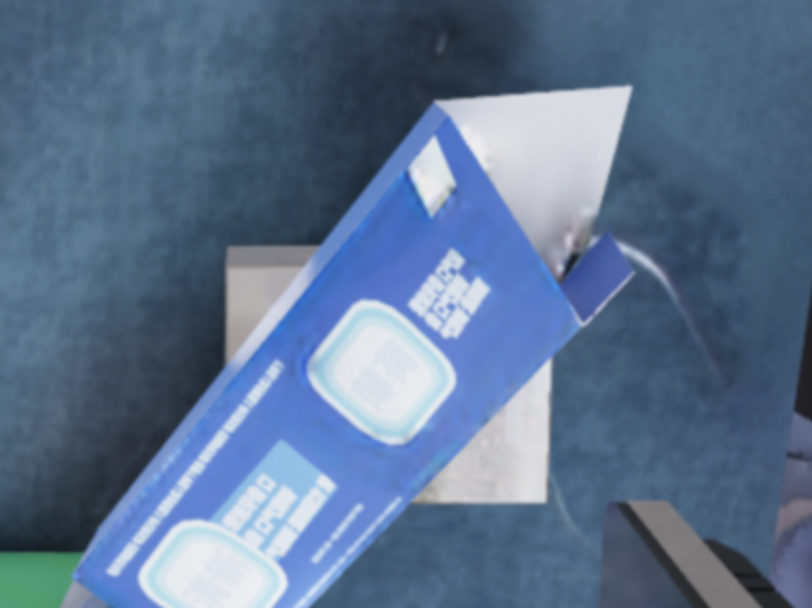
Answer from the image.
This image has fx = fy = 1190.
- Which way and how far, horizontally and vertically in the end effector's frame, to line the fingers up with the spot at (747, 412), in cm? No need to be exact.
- To center the spot at (747, 412) on the tool axis, the gripper moves 18 cm to the right and 6 cm down.
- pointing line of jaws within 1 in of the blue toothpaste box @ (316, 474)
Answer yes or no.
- No.
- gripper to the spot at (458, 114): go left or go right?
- Confirmed: right.
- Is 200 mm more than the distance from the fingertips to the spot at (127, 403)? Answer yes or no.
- No.
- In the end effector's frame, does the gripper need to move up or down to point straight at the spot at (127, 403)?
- In the gripper's frame, the vertical direction toward the spot at (127, 403) is down.
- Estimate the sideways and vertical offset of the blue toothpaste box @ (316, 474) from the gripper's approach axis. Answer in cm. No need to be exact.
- Go 1 cm to the right and 5 cm down.
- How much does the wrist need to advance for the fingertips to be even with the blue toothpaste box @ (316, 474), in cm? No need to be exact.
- The blue toothpaste box @ (316, 474): 19 cm.
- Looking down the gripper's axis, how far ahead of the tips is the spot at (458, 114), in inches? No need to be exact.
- That'd be 9 in.
